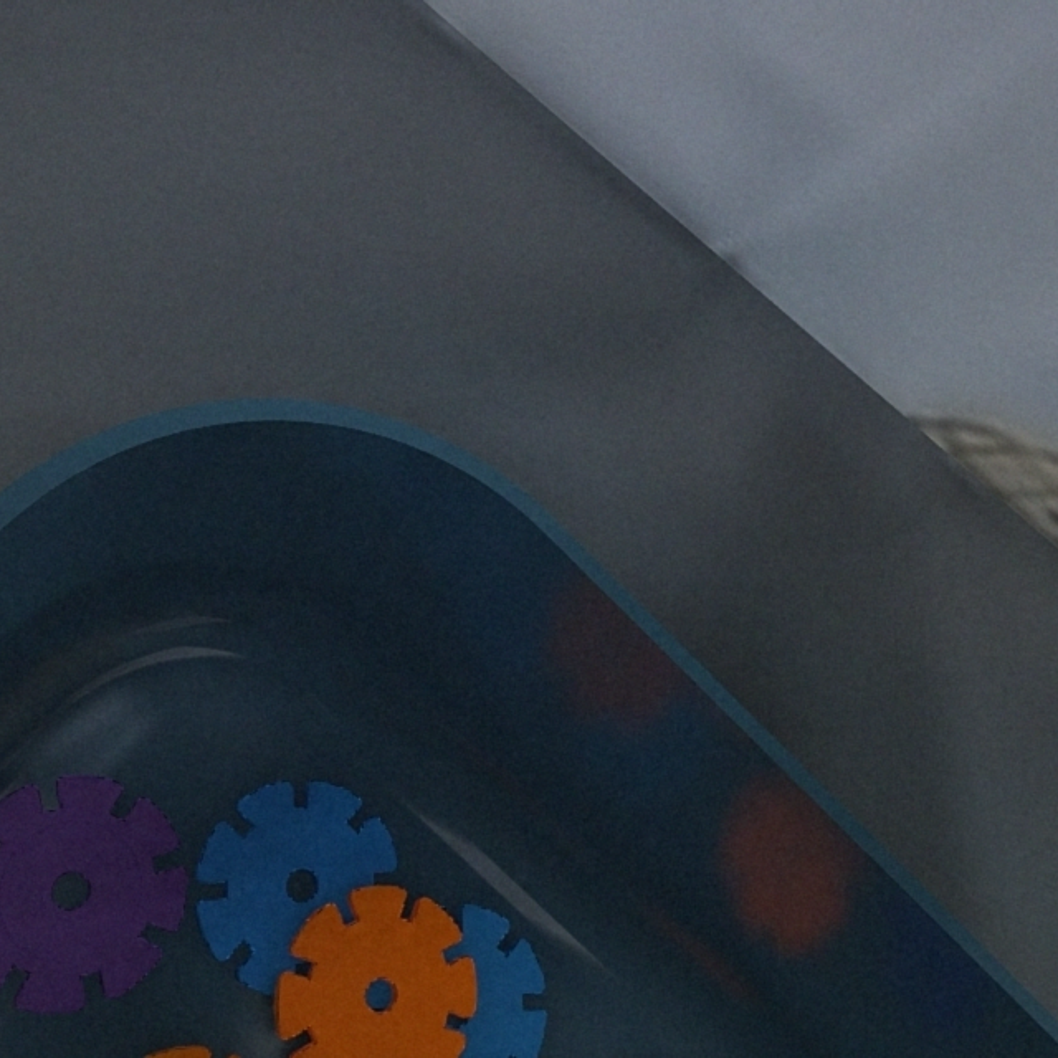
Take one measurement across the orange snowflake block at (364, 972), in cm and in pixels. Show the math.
True size ≈ 3.1 cm
Edge pixels: (281, 972), (474, 972)
Size in the image = 474 - 281 = 193 px
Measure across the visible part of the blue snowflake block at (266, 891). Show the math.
True size ≈ 3.1 cm
Edge pixels: (211, 953), (355, 795)
Size in the image = √((355 - 211)² + (953 - 795)²) = 214 px
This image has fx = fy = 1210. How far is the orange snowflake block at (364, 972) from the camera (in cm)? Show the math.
Distance from the camera = focal length · true size / size in the image = 1210 · 3.1 / 193 = 19.4 cm
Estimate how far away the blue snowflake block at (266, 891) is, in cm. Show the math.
Distance from the camera = focal length · true size / size in the image = 1210 · 3.1 / 214 = 17.5 cm
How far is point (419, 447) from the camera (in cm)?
14.9
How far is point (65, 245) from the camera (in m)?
0.20
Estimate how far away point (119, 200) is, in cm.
20.9
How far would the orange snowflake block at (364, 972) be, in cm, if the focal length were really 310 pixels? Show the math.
Distance from the camera = focal length · true size / size in the image = 310 · 3.1 / 193 = 5.0 cm
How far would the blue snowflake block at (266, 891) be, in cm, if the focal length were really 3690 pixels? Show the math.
Distance from the camera = focal length · true size / size in the image = 3690 · 3.1 / 214 = 53.5 cm
